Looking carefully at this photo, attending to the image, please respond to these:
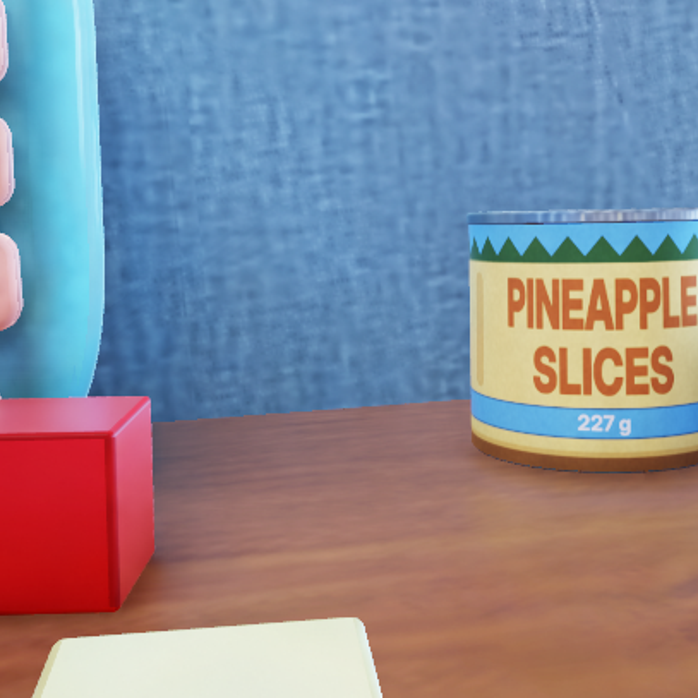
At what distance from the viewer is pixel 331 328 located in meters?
0.35

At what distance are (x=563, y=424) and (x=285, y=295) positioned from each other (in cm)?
10.5

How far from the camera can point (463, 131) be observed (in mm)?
346

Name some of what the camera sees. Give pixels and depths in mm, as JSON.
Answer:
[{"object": "red block", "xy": [76, 515], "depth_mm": 195}]

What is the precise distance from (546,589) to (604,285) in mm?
84

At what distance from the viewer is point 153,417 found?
0.34m

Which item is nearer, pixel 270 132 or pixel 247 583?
pixel 247 583

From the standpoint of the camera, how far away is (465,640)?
18.1cm

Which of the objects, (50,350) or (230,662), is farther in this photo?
(50,350)

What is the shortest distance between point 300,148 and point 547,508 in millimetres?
140

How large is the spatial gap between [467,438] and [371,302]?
0.06 metres

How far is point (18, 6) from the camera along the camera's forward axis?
0.21 meters

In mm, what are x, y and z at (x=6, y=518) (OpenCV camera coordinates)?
(-54, 26, 196)

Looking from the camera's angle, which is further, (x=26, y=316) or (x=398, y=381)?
(x=398, y=381)

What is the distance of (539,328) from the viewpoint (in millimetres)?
268

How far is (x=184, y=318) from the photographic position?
13.32 inches

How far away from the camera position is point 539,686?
0.542ft

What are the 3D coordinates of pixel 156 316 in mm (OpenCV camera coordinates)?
(-53, -9, 337)
